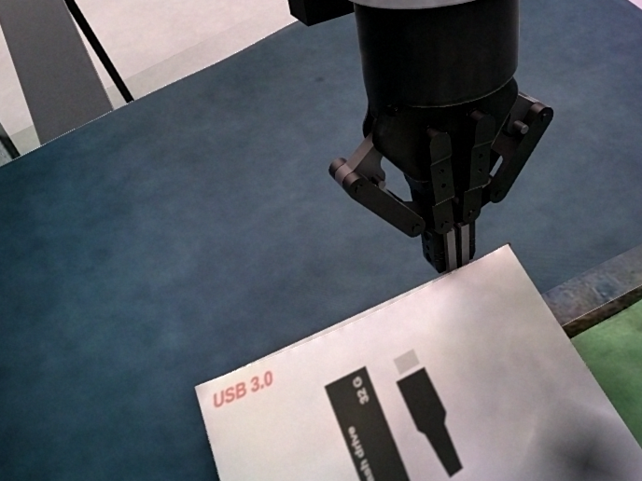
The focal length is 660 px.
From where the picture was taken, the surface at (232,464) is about 35.5 centimeters away.
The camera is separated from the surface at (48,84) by 112.5 centimeters.
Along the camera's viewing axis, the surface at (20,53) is 118.9 centimeters out.
